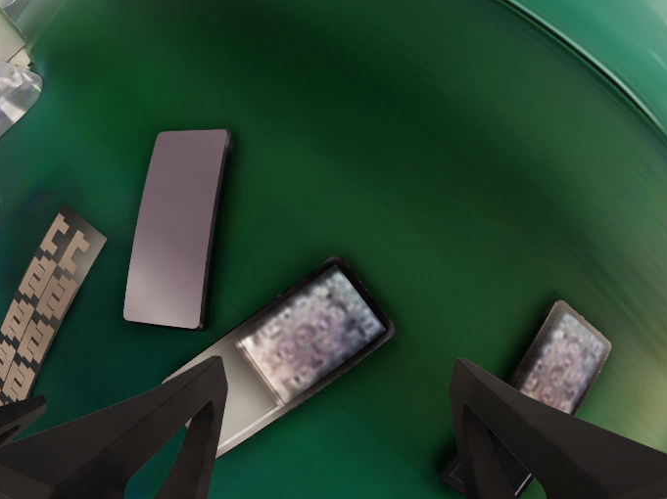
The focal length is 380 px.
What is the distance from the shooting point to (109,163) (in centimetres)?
23.4

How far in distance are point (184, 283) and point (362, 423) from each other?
0.407 feet

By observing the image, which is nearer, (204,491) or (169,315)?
(204,491)

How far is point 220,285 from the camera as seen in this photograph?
0.693 ft

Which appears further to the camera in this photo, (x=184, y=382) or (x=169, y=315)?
(x=169, y=315)

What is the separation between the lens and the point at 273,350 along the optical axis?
18.9 cm

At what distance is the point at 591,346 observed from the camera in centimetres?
18.5

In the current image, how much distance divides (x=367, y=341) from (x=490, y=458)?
0.106 meters

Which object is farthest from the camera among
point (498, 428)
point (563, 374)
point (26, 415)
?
point (563, 374)

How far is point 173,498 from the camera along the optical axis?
3.13 inches

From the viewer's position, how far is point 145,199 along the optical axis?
212mm

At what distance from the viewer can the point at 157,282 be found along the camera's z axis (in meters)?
0.199

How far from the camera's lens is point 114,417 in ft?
0.201

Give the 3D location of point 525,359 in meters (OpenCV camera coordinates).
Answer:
(0.106, 0.061, 0.185)

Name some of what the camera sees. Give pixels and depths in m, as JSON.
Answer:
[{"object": "phone", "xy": [194, 179], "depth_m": 0.215}]

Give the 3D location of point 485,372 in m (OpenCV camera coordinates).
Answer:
(0.041, 0.033, 0.093)

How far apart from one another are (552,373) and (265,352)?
16.0cm
